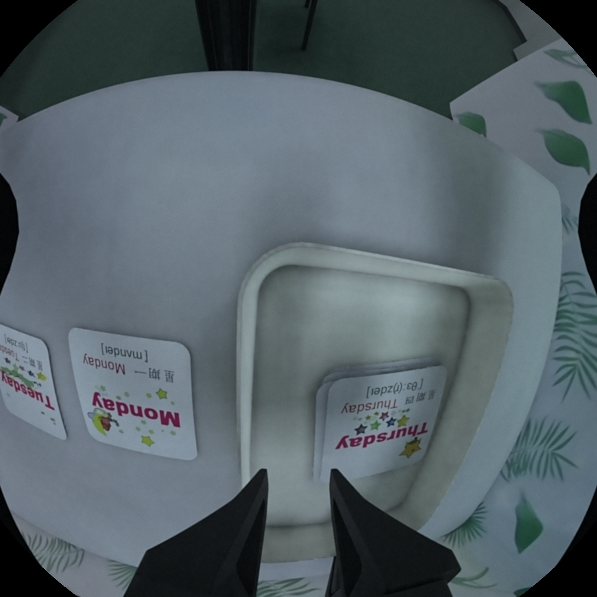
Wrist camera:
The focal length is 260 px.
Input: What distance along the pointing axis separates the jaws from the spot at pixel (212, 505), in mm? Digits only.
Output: 58
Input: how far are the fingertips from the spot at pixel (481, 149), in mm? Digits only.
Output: 283
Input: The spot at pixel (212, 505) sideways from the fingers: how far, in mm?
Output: 78 to the left
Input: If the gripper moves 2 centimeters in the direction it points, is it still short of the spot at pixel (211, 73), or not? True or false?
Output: True.
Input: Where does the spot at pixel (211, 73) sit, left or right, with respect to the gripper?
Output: left
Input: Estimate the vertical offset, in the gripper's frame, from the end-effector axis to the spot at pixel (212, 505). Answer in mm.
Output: 110 down
